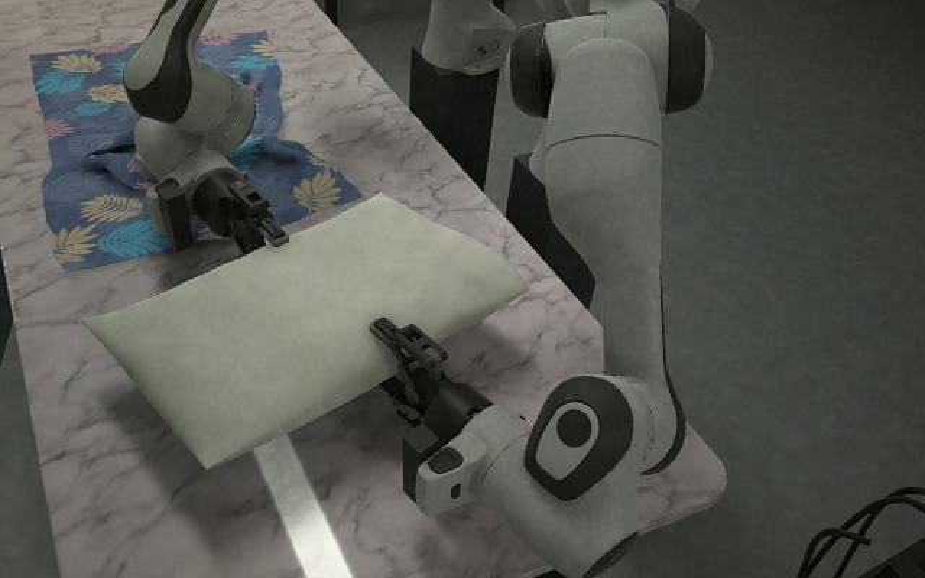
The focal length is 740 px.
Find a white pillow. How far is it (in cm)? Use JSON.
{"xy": [276, 337], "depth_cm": 78.2}
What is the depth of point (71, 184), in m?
1.136
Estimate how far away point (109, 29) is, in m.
1.517
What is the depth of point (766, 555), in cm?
159.9
